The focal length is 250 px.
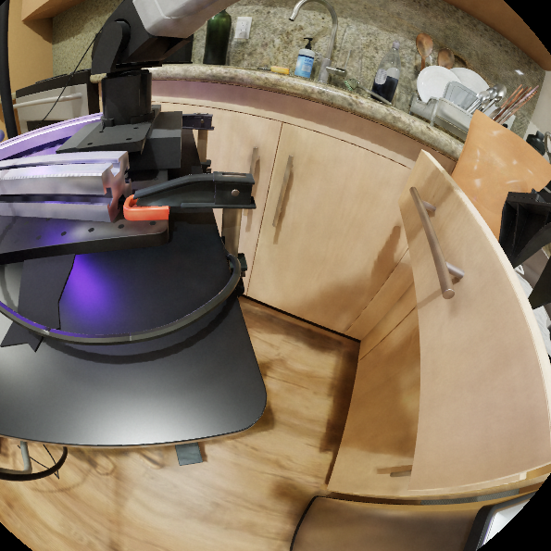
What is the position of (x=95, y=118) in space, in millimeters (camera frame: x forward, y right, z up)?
(229, -242, 215)

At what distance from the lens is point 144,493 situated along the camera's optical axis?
475 mm

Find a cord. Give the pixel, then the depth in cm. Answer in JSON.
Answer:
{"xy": [105, 337], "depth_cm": 8.9}

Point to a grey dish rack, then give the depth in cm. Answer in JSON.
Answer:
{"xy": [461, 120], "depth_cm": 44.6}

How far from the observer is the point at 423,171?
1.090 ft

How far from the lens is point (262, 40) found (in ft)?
2.409

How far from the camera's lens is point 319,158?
0.529m

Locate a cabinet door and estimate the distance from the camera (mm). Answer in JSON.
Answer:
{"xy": [329, 248], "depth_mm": 692}

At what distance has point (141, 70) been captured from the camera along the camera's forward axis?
0.179 meters

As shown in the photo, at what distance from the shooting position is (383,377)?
0.612 metres

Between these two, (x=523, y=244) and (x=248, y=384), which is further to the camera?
(x=523, y=244)

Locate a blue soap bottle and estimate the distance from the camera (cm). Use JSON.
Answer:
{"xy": [306, 68], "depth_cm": 73.0}

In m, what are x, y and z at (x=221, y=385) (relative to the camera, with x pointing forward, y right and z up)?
(0.118, -0.027, -0.057)

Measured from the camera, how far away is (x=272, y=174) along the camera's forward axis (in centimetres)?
59.3

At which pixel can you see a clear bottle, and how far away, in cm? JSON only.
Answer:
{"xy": [380, 85], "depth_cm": 70.0}

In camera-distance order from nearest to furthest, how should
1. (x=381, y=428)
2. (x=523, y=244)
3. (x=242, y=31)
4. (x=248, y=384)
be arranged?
(x=248, y=384) < (x=523, y=244) < (x=381, y=428) < (x=242, y=31)

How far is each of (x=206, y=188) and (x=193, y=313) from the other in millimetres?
106

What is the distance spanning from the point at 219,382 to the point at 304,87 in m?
0.523

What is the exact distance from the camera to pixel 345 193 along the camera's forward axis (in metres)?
0.567

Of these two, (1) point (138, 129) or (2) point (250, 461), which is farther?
(2) point (250, 461)

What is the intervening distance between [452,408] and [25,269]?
1.095ft

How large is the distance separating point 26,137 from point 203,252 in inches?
12.58
